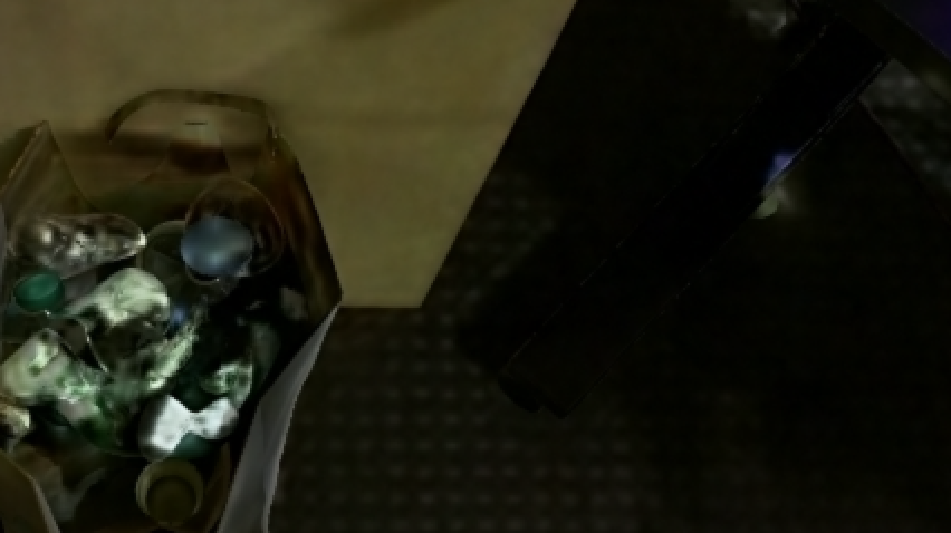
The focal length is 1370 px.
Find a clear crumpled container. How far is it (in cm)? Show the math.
Pixel: (68, 237)
Opposite edges: (6, 239), (142, 250)
Apparent size = sqrt((142 - 6)^2 + (250 - 239)^2) = 136 px
Actual size ≈ 9.7 cm
Depth = focal length * actual size / apparent size = 1370 * 9.7 / 136 = 97.7 cm
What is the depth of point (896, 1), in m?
0.609
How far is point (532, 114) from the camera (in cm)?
141.3
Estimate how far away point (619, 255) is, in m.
1.267
